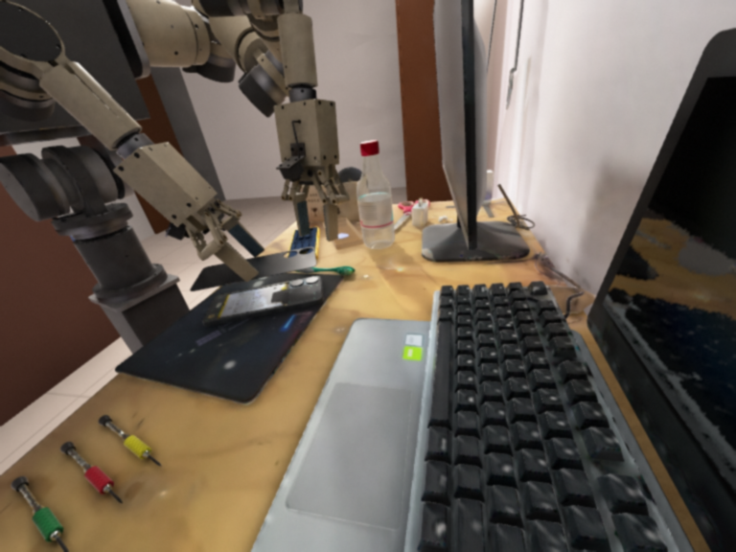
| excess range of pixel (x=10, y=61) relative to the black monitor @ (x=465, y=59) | 44 millimeters |
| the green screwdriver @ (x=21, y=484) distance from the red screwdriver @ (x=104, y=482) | 80 millimeters |
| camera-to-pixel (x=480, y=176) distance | 329 millimeters |
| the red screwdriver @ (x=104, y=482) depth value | 247 millimeters |
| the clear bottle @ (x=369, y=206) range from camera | 553 millimeters |
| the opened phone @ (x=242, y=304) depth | 461 millimeters |
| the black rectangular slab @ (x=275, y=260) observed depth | 459 millimeters |
